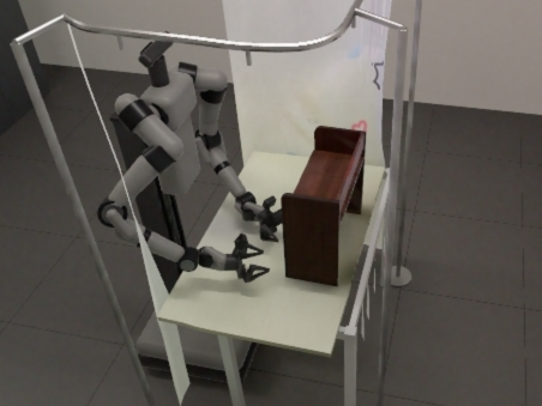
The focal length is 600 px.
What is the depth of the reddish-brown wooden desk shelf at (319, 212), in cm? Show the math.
Real size ≈ 54.4 cm
Endpoints: (311, 281), (331, 127)
Size in the image = √((331 - 311)² + (281 - 127)²) = 155 px
Distance from the camera = focal length × real size / size in the image = 600 × 54.4 / 155 = 210.6 cm
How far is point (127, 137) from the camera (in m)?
2.064
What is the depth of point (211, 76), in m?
2.087
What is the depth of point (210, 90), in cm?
210.8
